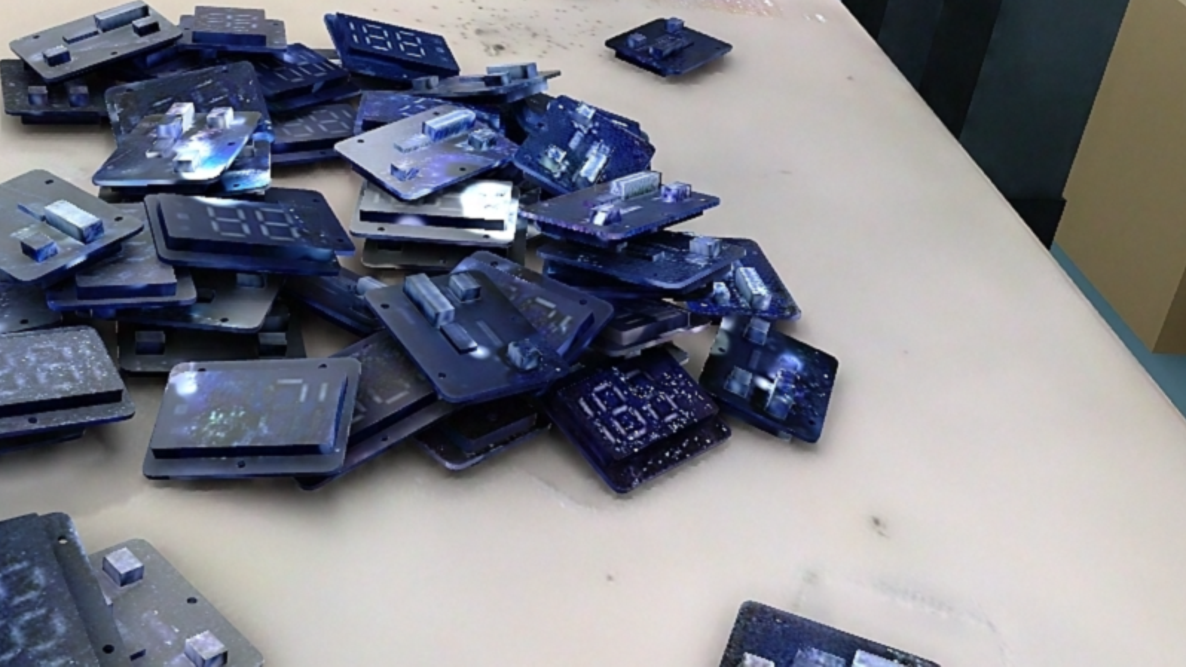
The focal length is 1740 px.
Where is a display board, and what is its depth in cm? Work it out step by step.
Location: (494, 223)
Edges: (356, 204), (516, 215)
Size in pixels = √((516 - 356)² + (215 - 204)²) = 160 px
Real size ≈ 4.3 cm
Depth = focal length · real size / size in pixels = 1740 · 4.3 / 160 = 46.8 cm
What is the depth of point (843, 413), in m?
0.450
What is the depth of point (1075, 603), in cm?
39.5
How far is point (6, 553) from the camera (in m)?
0.321
